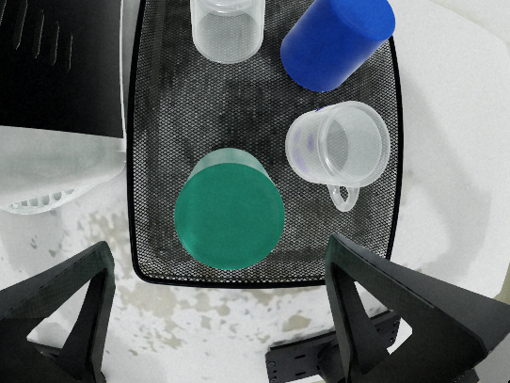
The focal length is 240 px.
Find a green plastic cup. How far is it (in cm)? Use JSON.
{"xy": [223, 214], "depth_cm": 12.0}
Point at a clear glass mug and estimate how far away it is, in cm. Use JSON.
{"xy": [360, 142], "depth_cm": 14.9}
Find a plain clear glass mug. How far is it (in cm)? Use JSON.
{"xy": [229, 7], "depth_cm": 13.1}
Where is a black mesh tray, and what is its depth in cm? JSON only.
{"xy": [218, 94], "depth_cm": 22.4}
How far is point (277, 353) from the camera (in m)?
0.243
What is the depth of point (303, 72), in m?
0.196
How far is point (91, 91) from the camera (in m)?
0.164
